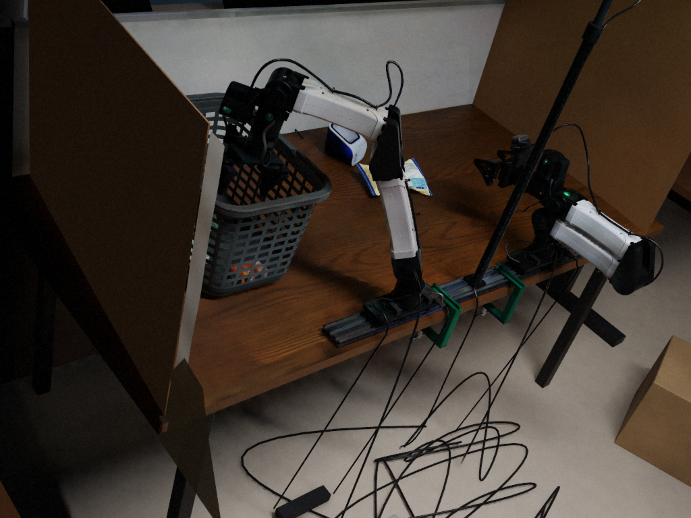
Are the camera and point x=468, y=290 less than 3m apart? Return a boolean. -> True
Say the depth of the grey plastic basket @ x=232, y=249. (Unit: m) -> 1.7m.
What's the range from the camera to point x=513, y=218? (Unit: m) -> 2.4m.
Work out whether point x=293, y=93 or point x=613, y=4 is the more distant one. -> Point x=613, y=4.
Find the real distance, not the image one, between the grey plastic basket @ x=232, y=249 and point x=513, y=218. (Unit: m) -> 1.0m.
